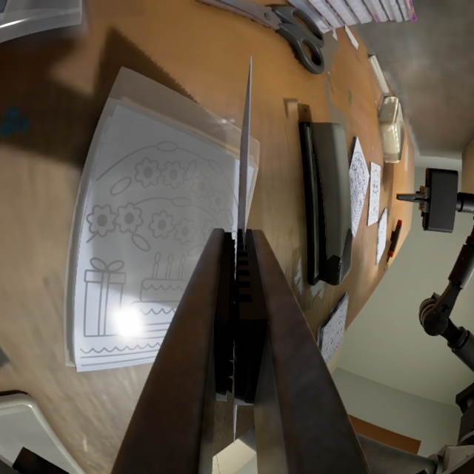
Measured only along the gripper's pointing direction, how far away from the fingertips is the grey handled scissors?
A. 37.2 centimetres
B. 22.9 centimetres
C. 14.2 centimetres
C. 14.2 centimetres
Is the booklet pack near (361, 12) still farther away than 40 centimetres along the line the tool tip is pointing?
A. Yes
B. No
B. No
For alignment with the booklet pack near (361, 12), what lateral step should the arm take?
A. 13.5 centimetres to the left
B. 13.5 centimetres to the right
B. 13.5 centimetres to the right
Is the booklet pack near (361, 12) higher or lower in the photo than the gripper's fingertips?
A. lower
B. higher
B. higher
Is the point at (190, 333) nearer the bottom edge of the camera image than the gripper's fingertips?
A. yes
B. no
A. yes
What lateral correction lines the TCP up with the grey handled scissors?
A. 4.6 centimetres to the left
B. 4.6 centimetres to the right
B. 4.6 centimetres to the right
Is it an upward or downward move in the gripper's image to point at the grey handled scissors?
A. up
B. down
A. up
